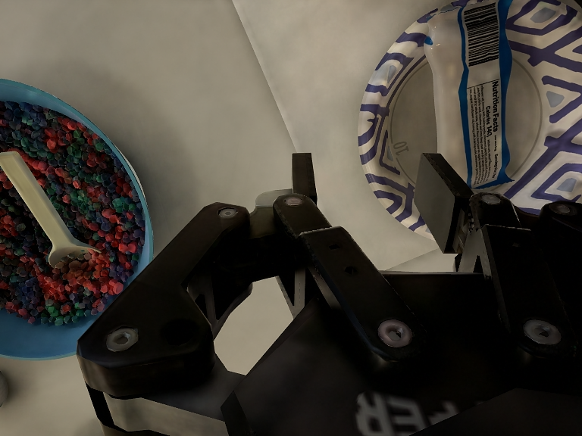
Prompt: what depth is the white spoon near [51, 228] at
[A] 24.6 centimetres
[B] 12.8 centimetres
[C] 3.5 centimetres
[D] 6.7 centimetres
Response: [A] 24.6 centimetres

Prompt: How much farther off is the point at [211, 103] than the snack bar wrapper near [480, 63]?
[A] 2.6 centimetres
[B] 5.1 centimetres
Response: [B] 5.1 centimetres

Prompt: From where the camera is, is the point at [124, 123] the more distant one compared to the point at [43, 100]?
[A] No
[B] Yes
Response: [B] Yes

Prompt: Distance between the white spoon near [51, 228] and the snack bar wrapper near [480, 63] please
[A] 26.1 centimetres
[B] 13.5 centimetres
Response: [A] 26.1 centimetres

